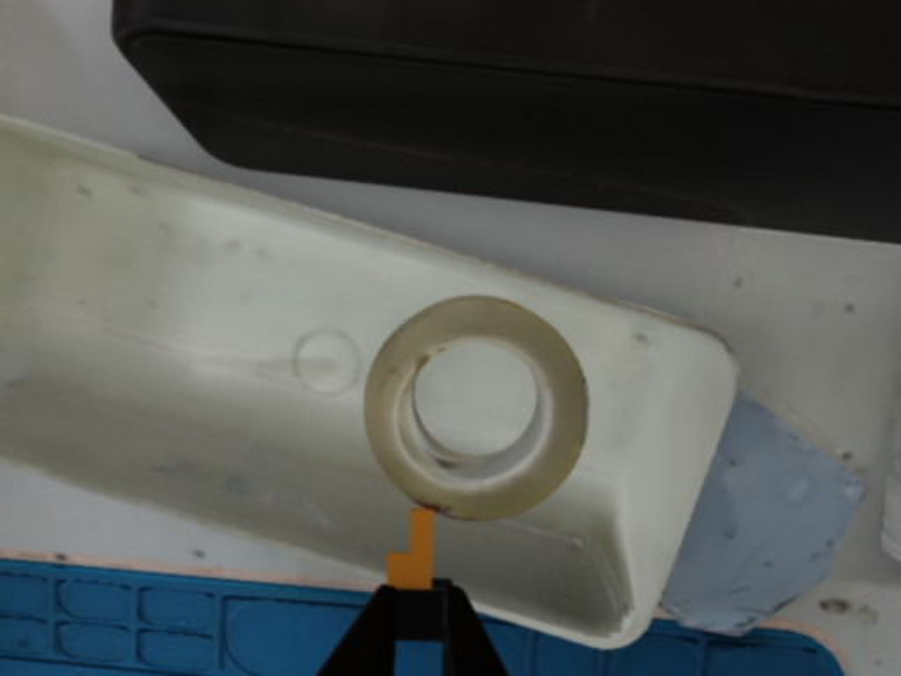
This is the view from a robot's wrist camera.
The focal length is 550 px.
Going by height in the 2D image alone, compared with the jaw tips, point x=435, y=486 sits higher.
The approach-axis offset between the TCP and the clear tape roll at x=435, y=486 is 2 in.
